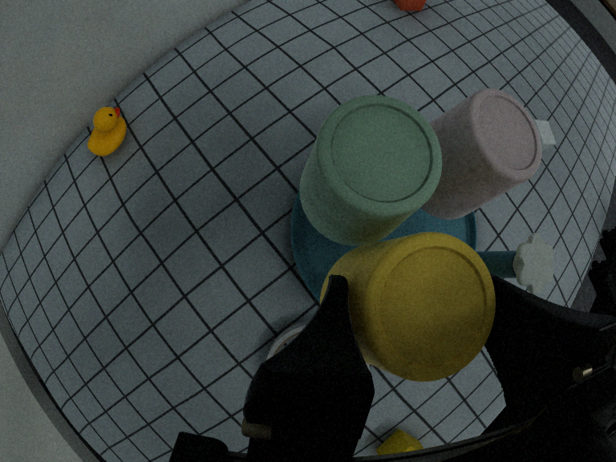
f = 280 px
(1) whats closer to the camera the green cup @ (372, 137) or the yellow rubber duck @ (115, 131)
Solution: green cup
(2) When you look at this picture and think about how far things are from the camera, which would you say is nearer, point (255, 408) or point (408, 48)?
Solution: point (255, 408)
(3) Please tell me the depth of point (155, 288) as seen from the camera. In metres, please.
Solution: 0.23
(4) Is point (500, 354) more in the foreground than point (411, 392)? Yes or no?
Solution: yes
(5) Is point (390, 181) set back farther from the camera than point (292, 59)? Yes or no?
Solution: no
